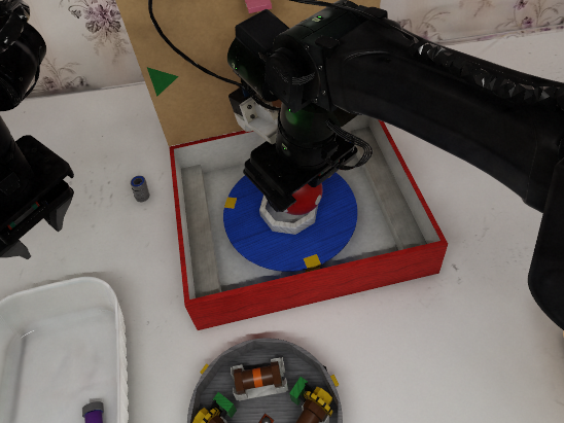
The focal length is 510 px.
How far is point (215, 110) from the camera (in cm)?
68.2
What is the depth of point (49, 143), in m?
0.851
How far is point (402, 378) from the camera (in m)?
0.540
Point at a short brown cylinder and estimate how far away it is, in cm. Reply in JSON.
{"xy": [246, 378], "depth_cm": 51.4}
